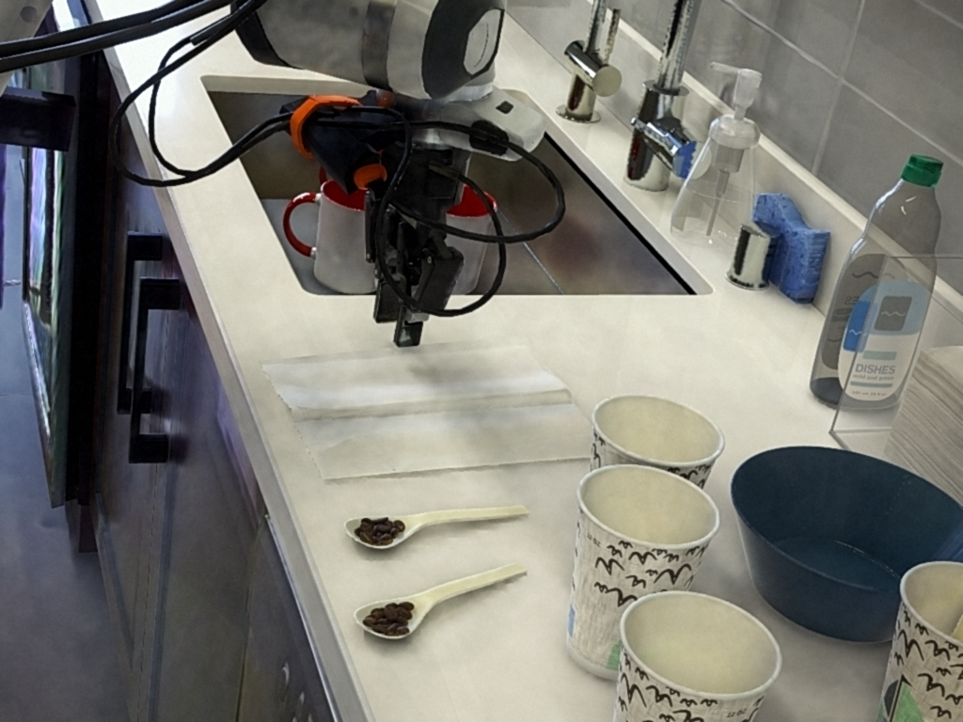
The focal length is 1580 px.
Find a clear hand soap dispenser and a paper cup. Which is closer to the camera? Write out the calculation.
Clear hand soap dispenser: pixel (712, 207), depth ~ 160.3 cm
Paper cup: pixel (626, 548), depth ~ 92.7 cm
Comparison: 92.7 < 160.3
Answer: paper cup
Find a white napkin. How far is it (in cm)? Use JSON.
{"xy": [328, 396], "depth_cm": 123.0}
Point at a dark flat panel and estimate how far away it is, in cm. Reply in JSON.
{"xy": [54, 382], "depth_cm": 227.4}
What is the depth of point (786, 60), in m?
1.613
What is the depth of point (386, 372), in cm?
128.3
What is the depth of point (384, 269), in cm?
110.0
